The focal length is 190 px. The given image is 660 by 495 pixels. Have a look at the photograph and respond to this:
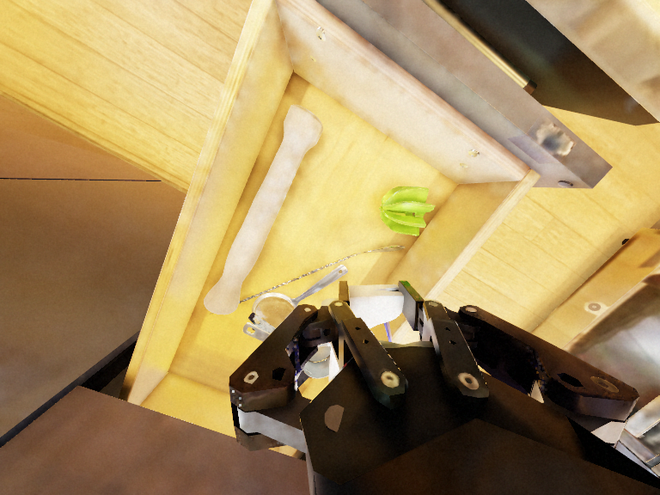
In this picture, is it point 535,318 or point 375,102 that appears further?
point 535,318

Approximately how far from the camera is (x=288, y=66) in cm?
20.2

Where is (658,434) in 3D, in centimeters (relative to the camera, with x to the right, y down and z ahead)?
(102.2, 58.1, 60.3)

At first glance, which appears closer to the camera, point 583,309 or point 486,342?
point 486,342

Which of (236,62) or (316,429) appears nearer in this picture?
(316,429)

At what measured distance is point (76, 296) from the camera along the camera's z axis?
27.1cm

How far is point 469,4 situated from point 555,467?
0.787 feet

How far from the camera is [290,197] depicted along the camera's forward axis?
10.23 inches

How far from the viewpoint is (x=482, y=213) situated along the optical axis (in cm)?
19.4

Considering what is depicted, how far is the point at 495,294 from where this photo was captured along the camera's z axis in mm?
1005

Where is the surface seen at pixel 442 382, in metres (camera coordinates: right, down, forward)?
(0.040, 0.049, 0.070)

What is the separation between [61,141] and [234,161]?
868 mm

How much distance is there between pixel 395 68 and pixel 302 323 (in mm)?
191

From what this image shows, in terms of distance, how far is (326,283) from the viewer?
29.3 cm

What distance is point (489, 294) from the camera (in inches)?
39.57

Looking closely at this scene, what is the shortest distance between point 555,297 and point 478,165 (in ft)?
4.49

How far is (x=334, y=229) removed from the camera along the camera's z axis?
0.900 ft
